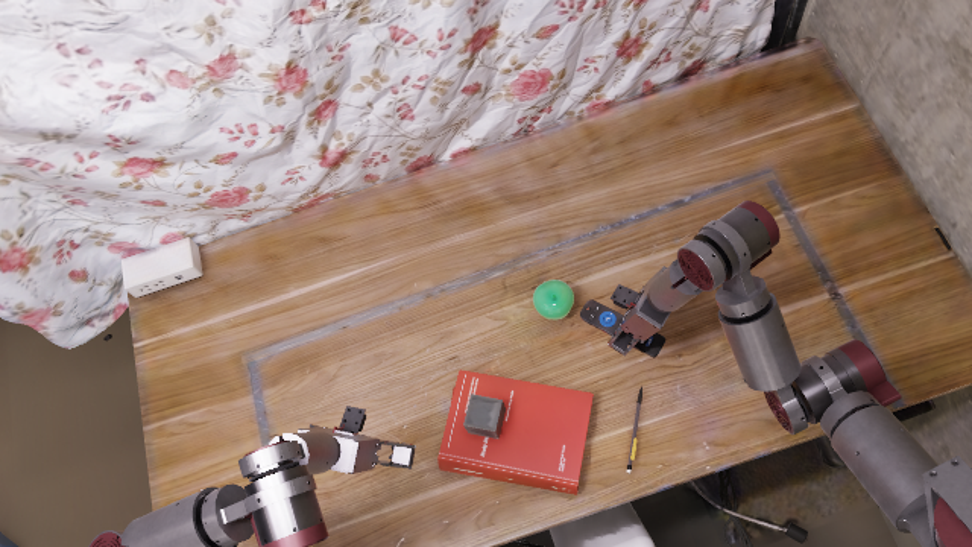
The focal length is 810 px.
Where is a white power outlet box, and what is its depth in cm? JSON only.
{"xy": [155, 266], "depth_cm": 158.0}
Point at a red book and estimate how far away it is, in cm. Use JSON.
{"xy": [541, 461], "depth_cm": 134.1}
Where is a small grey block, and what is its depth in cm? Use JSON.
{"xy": [483, 418], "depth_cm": 132.7}
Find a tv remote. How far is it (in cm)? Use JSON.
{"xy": [596, 309], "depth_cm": 131.3}
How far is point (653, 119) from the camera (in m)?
1.628
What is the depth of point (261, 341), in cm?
153.7
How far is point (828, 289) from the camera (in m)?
1.438
